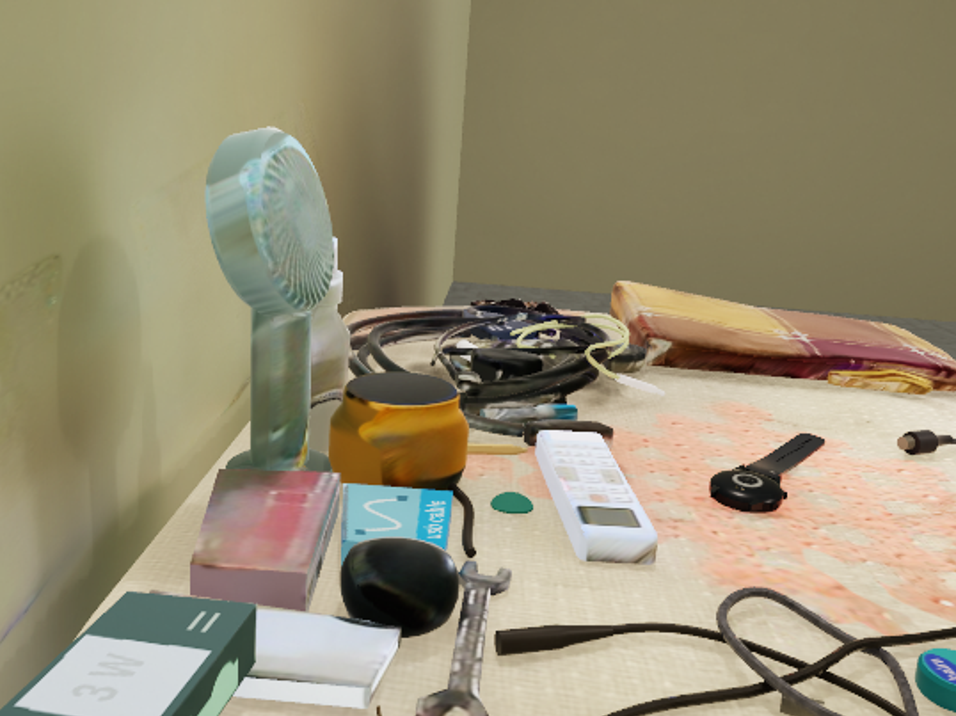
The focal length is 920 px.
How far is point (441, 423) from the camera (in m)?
0.538
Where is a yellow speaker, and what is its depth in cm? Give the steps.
Position in the image: (390, 450)
Edges: (332, 468), (465, 462)
Size in the image = sqrt((465 - 332)**2 + (468 - 462)**2) = 133 px
Actual size ~ 7.8 cm
Depth = focal length * actual size / size in the image = 920 * 7.8 / 133 = 54.0 cm
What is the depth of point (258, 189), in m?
0.468
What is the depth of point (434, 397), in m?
0.546
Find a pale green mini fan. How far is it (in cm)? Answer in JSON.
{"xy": [281, 219], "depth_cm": 48.5}
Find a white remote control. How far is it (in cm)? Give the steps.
Position in the image: (581, 489)
Edges: (558, 513), (629, 483)
Size in the image = sqrt((629 - 558)**2 + (513 - 483)**2) = 77 px
Actual size ~ 4.6 cm
Depth = focal length * actual size / size in the image = 920 * 4.6 / 77 = 55.0 cm
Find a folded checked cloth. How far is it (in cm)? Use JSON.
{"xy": [745, 350], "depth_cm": 83.0}
